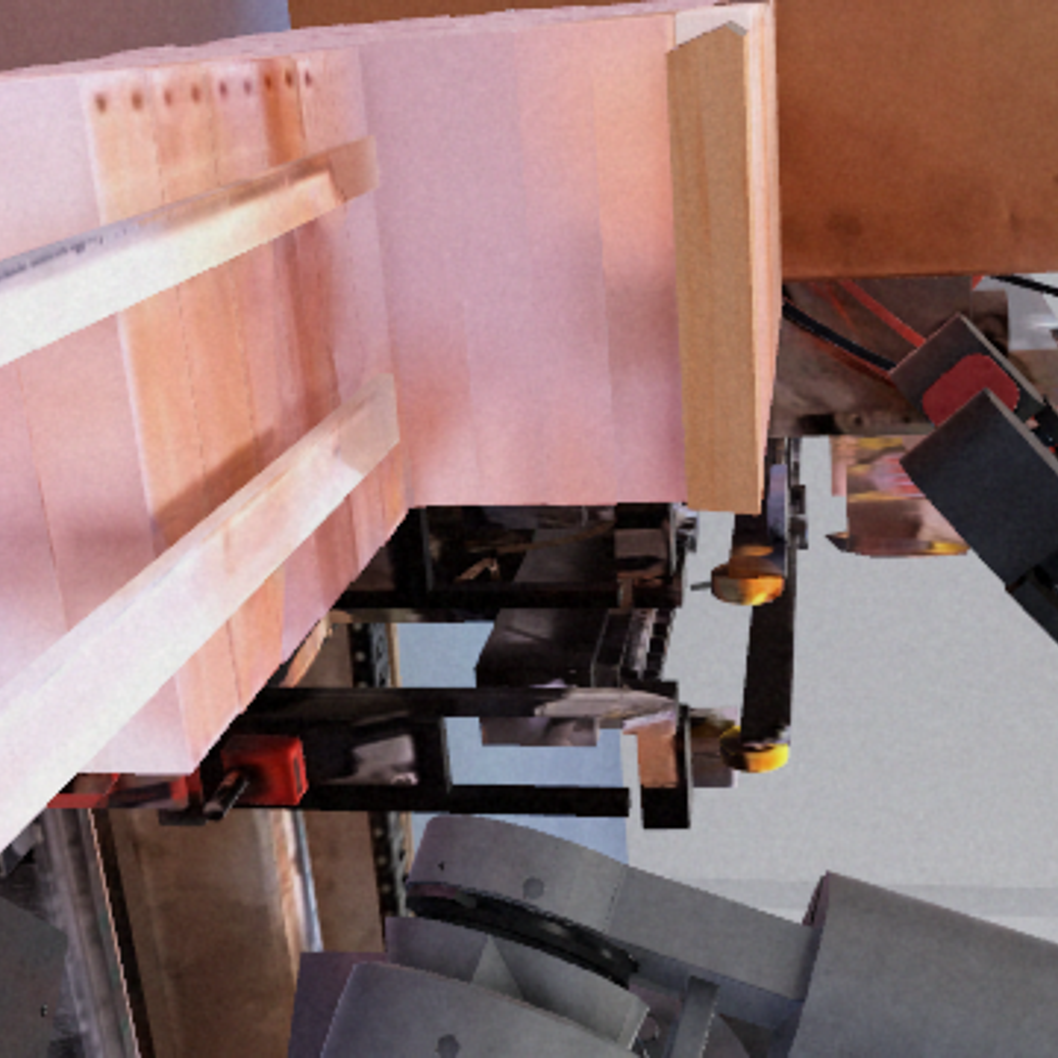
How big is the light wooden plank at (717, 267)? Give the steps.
Actual size: about 18.0 cm
Endpoints: (706, 32), (729, 511)
Size in pixels = sqrt((729 - 706)^2 + (511 - 32)^2) = 480 px
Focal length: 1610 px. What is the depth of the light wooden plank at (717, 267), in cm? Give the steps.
Depth = focal length * actual size / size in pixels = 1610 * 18.0 / 480 = 60.4 cm
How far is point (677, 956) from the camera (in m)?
0.480
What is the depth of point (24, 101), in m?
0.378
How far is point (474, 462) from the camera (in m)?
0.652
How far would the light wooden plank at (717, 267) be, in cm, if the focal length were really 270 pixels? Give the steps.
Depth = focal length * actual size / size in pixels = 270 * 18.0 / 480 = 10.1 cm
